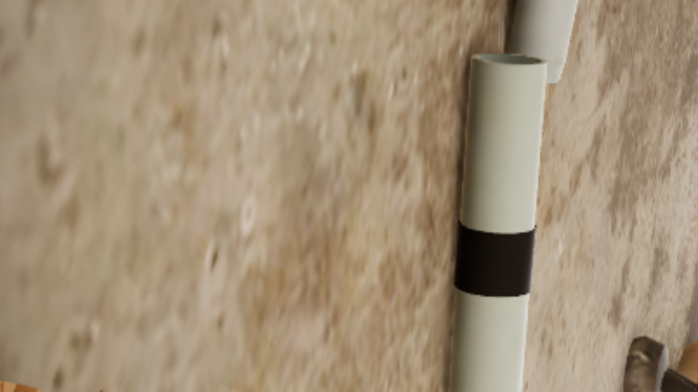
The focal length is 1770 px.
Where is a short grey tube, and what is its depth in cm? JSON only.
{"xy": [521, 84], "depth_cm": 40.9}
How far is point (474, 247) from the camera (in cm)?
41.9
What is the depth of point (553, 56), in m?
0.439
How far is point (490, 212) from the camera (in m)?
0.416
